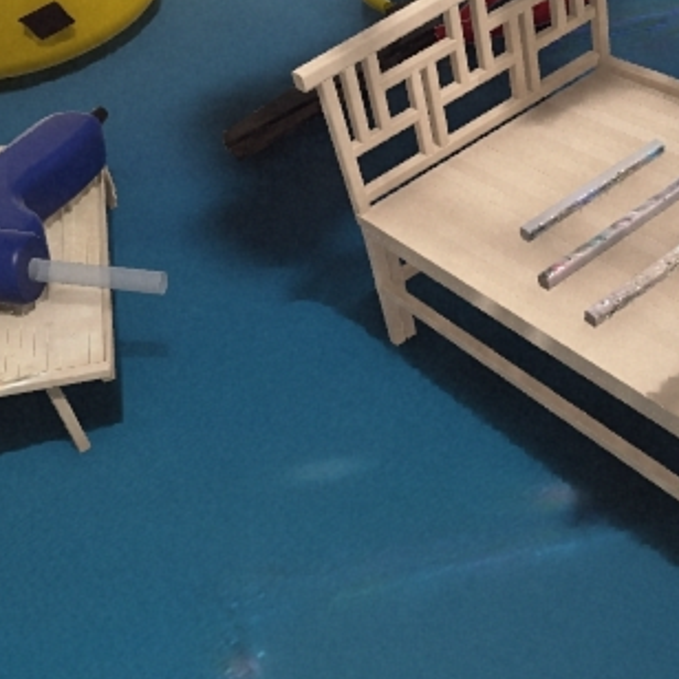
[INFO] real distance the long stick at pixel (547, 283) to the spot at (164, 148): 25.3 centimetres.
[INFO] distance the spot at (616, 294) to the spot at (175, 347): 16.5 centimetres.
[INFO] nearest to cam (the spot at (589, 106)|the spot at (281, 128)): The spot at (589, 106).
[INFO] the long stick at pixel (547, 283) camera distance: 26.0 centimetres.
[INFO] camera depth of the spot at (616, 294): 25.0 centimetres.
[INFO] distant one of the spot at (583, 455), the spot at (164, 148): The spot at (164, 148).
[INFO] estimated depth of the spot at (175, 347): 36.2 centimetres.
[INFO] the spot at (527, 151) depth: 30.9 centimetres.
